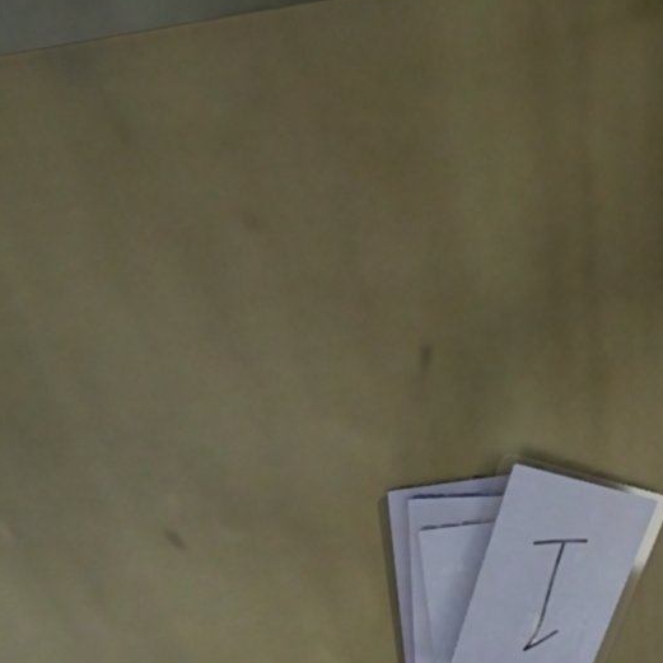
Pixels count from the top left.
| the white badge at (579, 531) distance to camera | 17.2 cm. |
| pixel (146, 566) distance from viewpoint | 21.1 cm. |
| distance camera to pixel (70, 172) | 20.7 cm. |
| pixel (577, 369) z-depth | 18.2 cm. |
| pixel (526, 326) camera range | 18.5 cm. |
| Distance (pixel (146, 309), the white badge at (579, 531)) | 18.0 cm. |
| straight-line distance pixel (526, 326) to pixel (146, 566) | 18.2 cm. |
